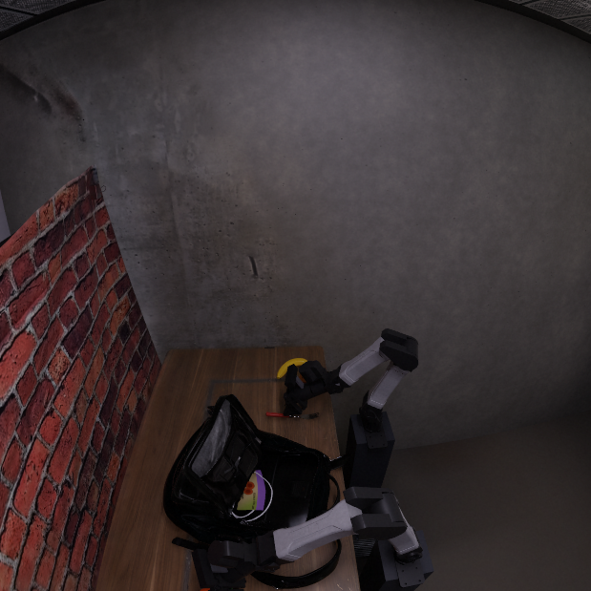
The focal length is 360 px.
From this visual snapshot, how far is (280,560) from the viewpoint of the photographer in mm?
578

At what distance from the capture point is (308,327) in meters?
1.600

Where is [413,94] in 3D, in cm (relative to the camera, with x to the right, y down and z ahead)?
(43.1, -74.9, 113.0)

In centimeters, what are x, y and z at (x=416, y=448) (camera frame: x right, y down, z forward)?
(77.5, 98.3, 206.4)

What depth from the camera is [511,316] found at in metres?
1.621

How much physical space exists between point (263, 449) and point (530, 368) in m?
1.699

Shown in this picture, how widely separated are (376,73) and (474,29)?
46.8 centimetres

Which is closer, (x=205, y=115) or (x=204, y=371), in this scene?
(x=205, y=115)

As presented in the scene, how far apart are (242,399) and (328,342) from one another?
504 millimetres

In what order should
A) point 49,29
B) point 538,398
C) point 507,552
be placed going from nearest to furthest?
point 49,29 < point 507,552 < point 538,398

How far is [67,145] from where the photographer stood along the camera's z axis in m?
1.155

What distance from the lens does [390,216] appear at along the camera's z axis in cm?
136.4

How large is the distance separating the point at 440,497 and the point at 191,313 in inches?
67.17

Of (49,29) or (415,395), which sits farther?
(415,395)

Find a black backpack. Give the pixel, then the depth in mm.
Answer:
(289, 465), 1010 mm

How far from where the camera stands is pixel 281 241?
4.598 feet

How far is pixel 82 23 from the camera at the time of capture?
918mm

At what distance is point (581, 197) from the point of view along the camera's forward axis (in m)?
1.311
